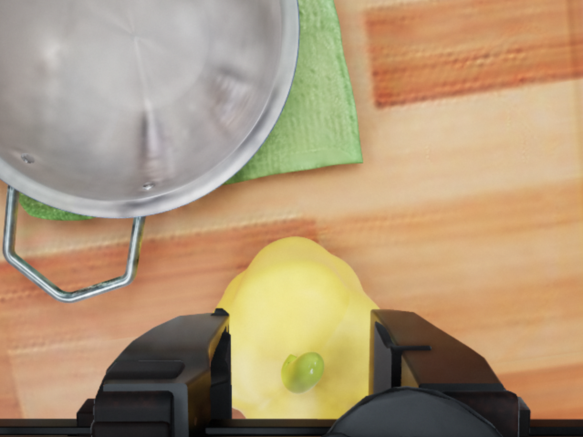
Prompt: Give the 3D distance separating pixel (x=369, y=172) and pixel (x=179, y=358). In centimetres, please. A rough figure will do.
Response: Straight line: 12 centimetres.

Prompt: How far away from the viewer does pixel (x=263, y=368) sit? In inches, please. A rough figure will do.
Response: That's 7 inches.

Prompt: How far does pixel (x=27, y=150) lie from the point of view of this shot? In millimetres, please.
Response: Close to 205 millimetres.

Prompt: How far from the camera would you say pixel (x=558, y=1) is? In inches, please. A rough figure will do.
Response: That's 9 inches.

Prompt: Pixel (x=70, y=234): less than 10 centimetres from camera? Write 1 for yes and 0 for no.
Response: 0

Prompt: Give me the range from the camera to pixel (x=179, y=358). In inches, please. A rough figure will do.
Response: Close to 5 inches.

